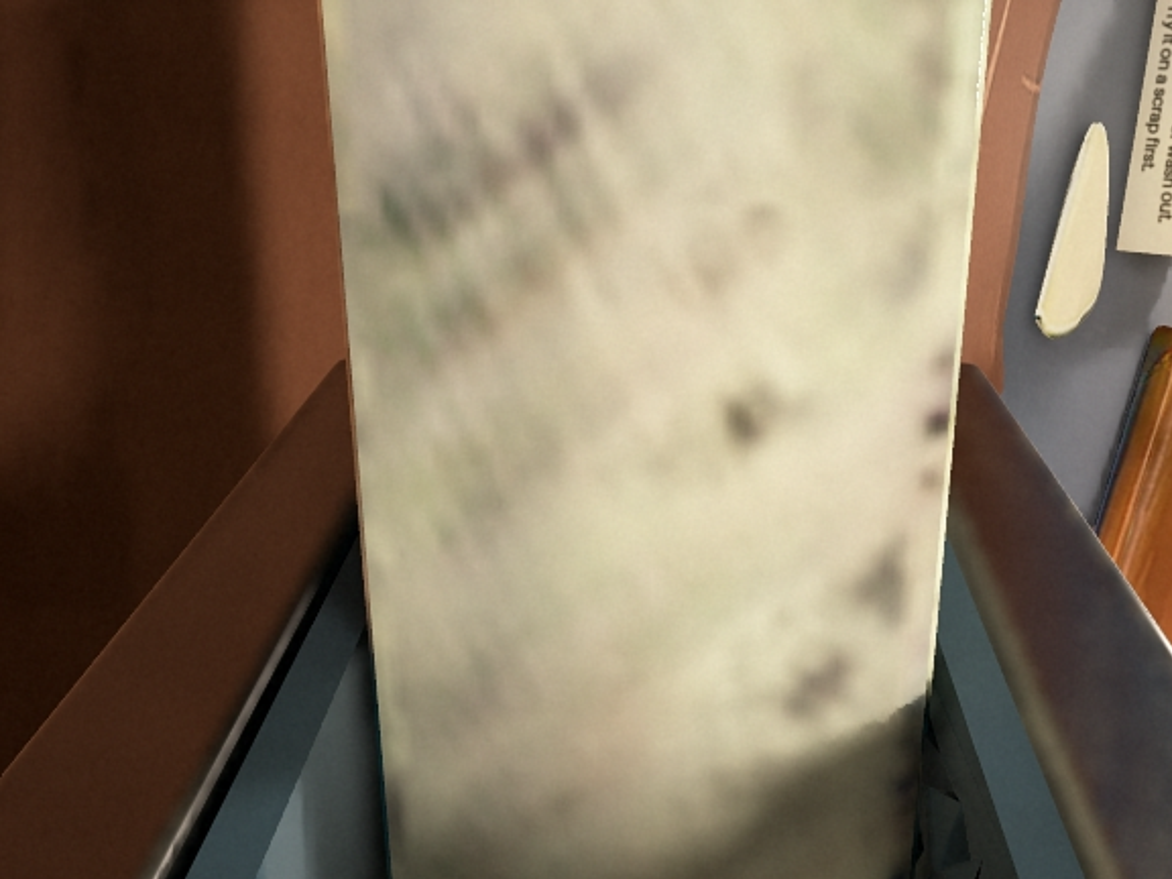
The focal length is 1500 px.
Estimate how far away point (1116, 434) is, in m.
0.493
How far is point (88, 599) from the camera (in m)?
0.144
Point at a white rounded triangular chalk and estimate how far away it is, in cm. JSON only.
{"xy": [1079, 257], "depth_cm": 39.7}
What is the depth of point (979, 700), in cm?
5.4
